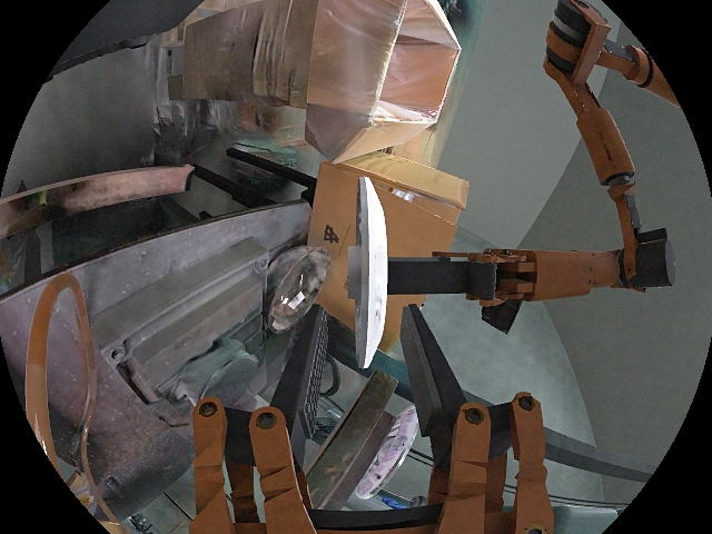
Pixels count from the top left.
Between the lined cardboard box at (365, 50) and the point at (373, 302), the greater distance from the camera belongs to the lined cardboard box at (365, 50).
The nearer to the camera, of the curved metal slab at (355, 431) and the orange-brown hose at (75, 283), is the orange-brown hose.
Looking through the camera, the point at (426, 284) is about 16.0cm away.
